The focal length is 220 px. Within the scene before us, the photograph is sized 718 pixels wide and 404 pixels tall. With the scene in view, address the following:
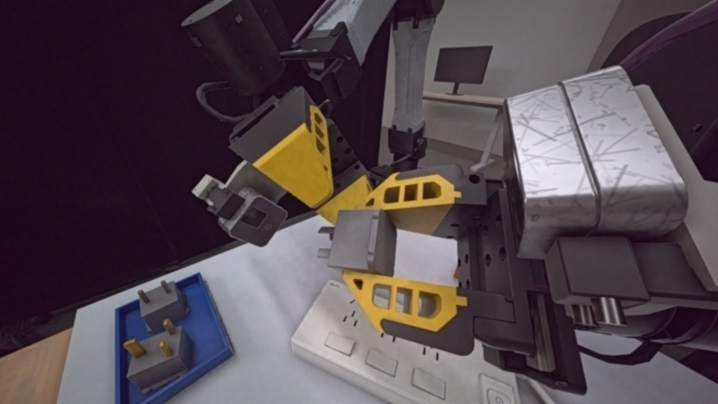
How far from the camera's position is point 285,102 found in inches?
5.13

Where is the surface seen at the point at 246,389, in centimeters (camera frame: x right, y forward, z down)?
(-10.7, 20.7, 17.8)

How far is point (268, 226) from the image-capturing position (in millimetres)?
202

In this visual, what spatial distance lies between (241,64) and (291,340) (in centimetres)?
26.2

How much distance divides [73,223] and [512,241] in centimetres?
124.6

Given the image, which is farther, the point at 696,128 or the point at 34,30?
the point at 34,30

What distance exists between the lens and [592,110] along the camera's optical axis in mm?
49

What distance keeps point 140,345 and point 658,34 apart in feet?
1.30

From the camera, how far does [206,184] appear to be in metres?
0.19

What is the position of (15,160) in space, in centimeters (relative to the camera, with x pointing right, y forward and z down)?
(-99.2, 63.0, -11.9)

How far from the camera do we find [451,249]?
0.39 meters

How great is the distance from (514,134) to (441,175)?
0.221ft

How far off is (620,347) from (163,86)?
1.35 m

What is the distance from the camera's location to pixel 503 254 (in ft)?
0.34

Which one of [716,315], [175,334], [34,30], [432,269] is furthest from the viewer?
[34,30]

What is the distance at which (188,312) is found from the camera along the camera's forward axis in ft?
0.86

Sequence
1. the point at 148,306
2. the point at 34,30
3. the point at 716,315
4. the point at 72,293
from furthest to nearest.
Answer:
the point at 72,293, the point at 34,30, the point at 148,306, the point at 716,315

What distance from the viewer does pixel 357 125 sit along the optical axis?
152.3cm

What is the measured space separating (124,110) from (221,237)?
682 millimetres

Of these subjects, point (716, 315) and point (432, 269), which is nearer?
point (716, 315)

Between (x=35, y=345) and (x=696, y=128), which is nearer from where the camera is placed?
(x=696, y=128)

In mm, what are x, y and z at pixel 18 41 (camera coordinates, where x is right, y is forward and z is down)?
(-913, 585, -430)

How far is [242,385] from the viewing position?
0.21m
